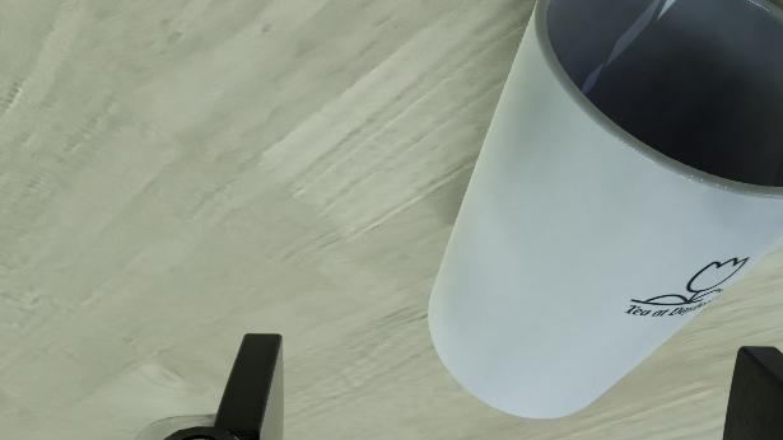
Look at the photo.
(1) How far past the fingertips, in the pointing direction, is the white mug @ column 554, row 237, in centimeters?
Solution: 4.0
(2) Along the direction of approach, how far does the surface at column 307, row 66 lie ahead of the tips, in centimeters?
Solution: 13.0
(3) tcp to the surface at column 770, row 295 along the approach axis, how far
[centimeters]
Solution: 12.7
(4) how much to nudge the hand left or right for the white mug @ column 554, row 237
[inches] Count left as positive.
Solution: -0.8
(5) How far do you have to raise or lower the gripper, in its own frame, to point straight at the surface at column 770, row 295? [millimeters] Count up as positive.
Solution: -37
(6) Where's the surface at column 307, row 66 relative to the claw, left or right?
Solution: left
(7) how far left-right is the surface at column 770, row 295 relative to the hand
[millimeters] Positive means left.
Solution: -122
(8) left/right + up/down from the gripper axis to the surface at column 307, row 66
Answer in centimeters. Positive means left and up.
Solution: 4.6, 4.6
